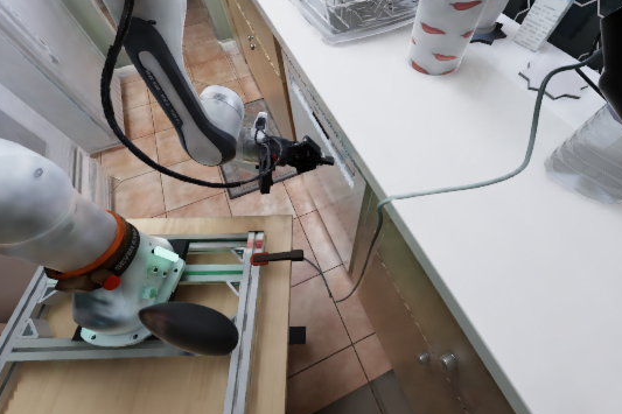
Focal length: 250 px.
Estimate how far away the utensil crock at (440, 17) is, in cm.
52.0
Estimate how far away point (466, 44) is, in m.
0.57
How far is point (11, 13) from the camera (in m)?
1.13
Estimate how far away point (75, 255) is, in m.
0.37
